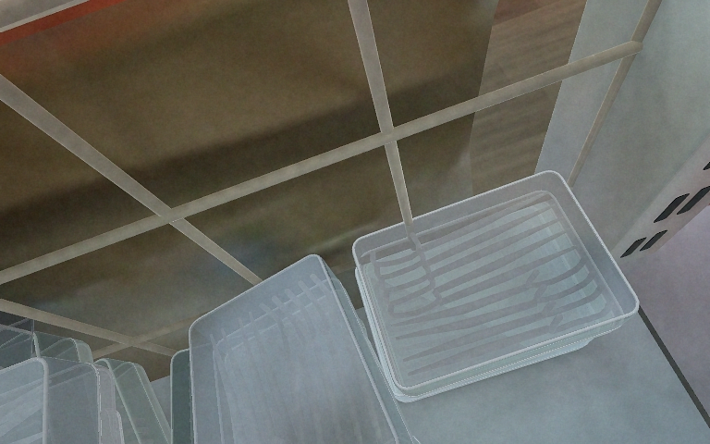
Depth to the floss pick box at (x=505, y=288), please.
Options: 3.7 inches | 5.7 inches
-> 5.7 inches
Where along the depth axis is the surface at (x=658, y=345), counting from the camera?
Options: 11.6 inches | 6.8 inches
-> 6.8 inches
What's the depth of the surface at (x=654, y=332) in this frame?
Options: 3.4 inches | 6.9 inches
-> 6.9 inches
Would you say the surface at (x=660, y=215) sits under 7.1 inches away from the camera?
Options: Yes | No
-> Yes
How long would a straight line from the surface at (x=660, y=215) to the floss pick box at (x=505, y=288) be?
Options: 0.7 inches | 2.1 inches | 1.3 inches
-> 2.1 inches
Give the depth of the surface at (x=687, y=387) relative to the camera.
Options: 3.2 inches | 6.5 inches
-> 6.5 inches
